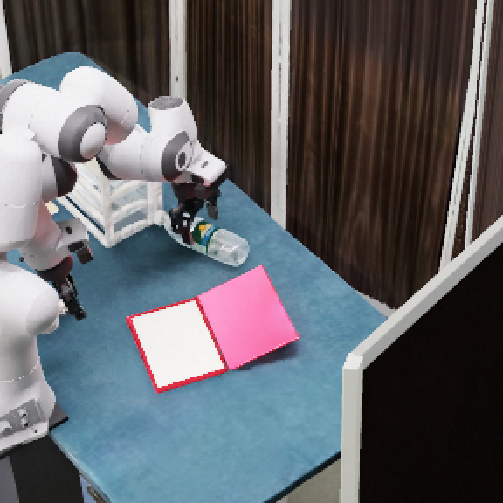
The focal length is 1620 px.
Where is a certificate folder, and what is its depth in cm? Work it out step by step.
Position in the image: (187, 346)
Edge pixels: (141, 358), (282, 304)
Size in the image = sqrt((282 - 141)^2 + (358 - 304)^2) = 151 px
Actual size: about 30.7 cm
Distance from the camera = focal length * actual size / size in the image = 1620 * 30.7 / 151 = 329.4 cm
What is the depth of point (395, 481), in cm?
222.6
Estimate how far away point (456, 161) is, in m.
3.572
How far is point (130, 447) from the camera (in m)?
3.114
